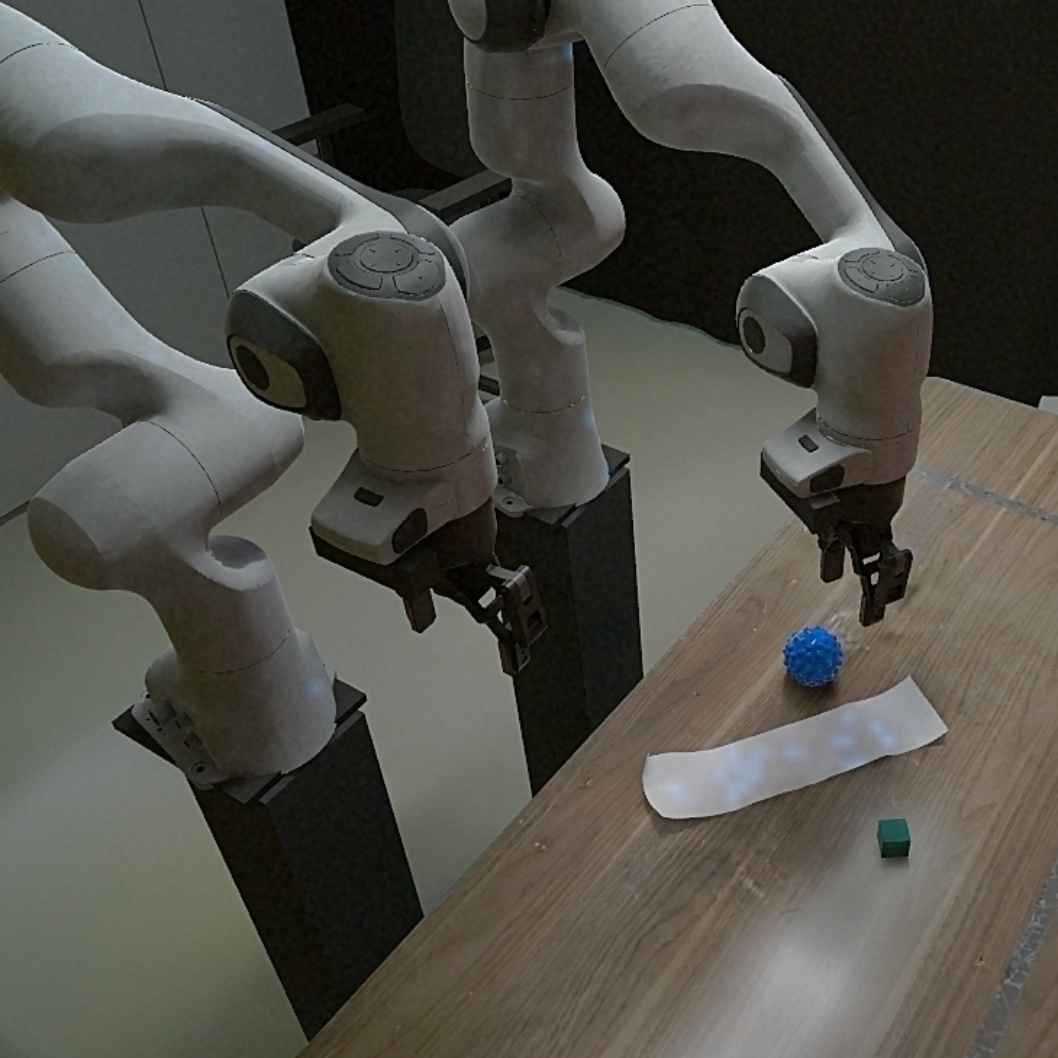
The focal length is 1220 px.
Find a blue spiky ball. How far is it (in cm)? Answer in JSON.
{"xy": [813, 655], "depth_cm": 127.7}
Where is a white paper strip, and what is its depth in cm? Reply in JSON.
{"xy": [858, 736], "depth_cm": 125.8}
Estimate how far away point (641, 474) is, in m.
3.030
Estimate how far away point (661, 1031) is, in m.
1.027
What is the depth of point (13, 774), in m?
2.356
